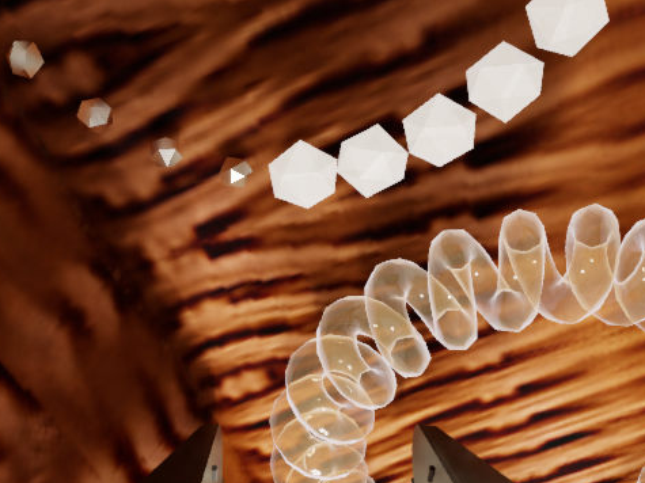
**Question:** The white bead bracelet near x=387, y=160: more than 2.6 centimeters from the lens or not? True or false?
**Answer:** True

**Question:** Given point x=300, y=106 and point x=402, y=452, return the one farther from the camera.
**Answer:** point x=402, y=452

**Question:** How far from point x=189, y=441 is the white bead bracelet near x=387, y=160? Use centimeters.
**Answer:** 3.0

